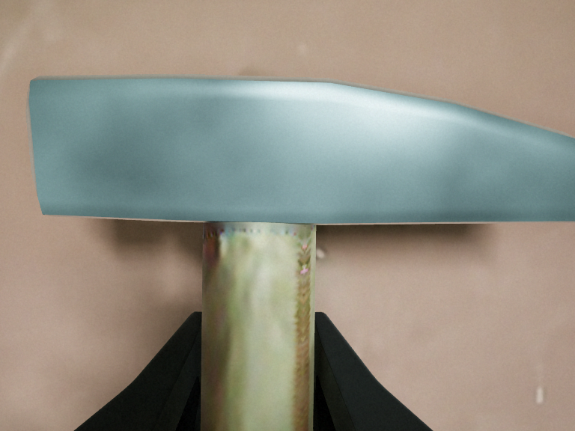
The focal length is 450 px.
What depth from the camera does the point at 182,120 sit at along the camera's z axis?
78 millimetres

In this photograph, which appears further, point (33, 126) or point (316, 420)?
point (316, 420)

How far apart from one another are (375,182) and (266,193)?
0.065 ft

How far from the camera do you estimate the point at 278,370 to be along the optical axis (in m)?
0.091

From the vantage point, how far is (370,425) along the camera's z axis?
0.066m

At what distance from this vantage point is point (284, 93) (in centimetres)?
7.8

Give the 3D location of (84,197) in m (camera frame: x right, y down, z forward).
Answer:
(-0.037, -0.003, 0.081)

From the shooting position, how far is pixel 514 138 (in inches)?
3.21

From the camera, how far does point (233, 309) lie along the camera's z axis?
88 mm

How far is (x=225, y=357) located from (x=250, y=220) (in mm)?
29

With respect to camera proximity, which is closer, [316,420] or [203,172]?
[203,172]

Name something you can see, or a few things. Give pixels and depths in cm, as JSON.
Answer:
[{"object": "hammer", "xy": [354, 167], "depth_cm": 8.1}]

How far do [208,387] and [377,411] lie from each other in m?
0.040

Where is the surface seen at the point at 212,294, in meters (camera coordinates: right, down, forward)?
(-0.015, 0.016, 0.090)

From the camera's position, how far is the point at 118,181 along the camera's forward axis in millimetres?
81

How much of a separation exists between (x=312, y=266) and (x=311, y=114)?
0.104ft

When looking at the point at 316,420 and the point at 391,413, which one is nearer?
the point at 391,413

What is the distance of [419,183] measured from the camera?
8.2cm
